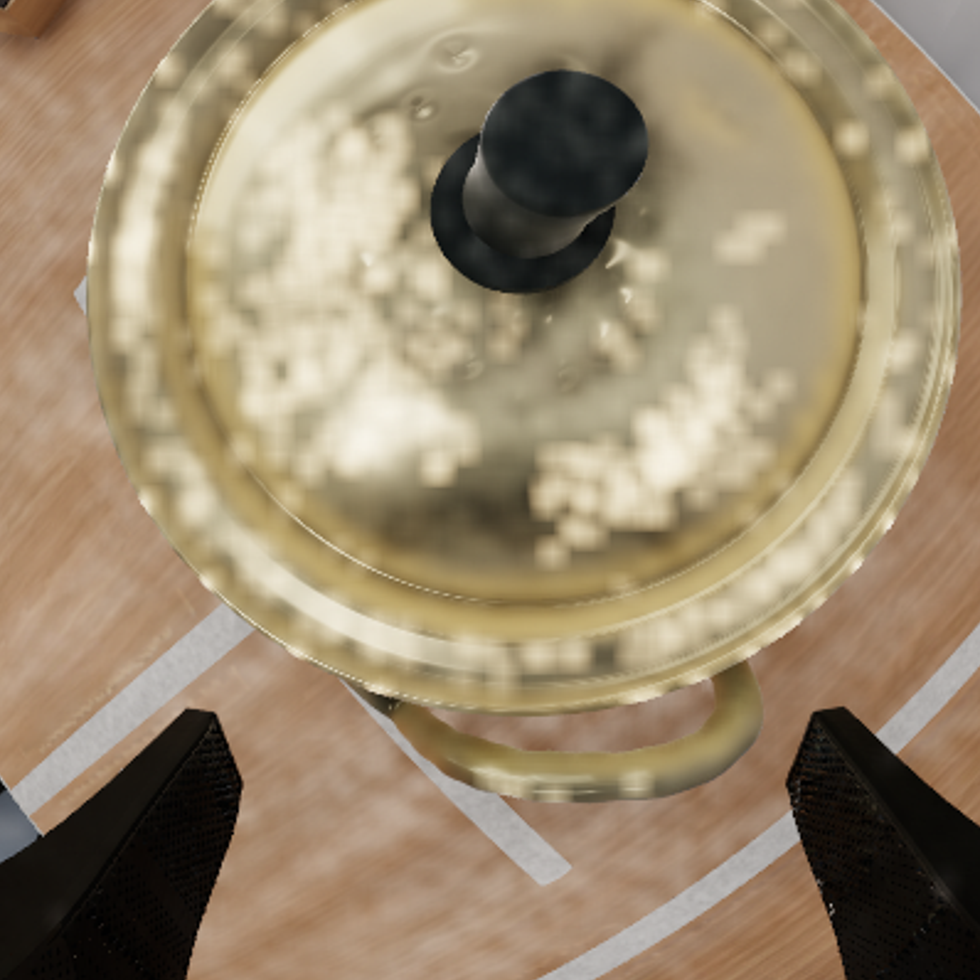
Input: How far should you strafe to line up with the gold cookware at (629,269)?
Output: Lining my fingers up with the gold cookware takes a sideways move of 2cm right.
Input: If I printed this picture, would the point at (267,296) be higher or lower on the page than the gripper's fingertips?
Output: In the picture, the point at (267,296) appears higher than the gripper's fingertips.
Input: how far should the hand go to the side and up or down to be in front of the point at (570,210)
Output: Getting the TCP in line with the point at (570,210) takes 1cm right and 9cm up.
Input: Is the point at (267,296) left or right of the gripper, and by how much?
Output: Lining my fingers up with the point at (267,296) takes a sideways move of 4cm left.
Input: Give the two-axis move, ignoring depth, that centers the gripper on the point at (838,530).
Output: The horizontal and vertical correction to target the point at (838,530) is 6cm right and 3cm up.
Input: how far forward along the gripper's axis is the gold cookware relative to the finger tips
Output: The forward offset of the gold cookware from the gripper's fingertips along the approach axis is 3cm.
